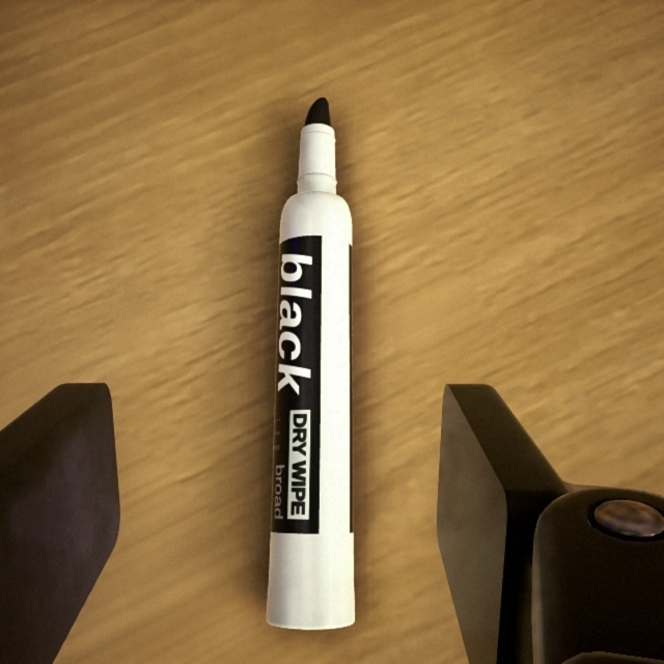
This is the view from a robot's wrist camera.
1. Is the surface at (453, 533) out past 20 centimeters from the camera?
no
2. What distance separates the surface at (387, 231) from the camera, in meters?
0.179 meters
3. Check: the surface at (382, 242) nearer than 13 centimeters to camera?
no
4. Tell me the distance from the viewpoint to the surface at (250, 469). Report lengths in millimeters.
167 millimeters
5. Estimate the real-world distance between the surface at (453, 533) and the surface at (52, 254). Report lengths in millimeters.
132 millimeters
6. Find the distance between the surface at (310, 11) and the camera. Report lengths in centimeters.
19.2 centimeters
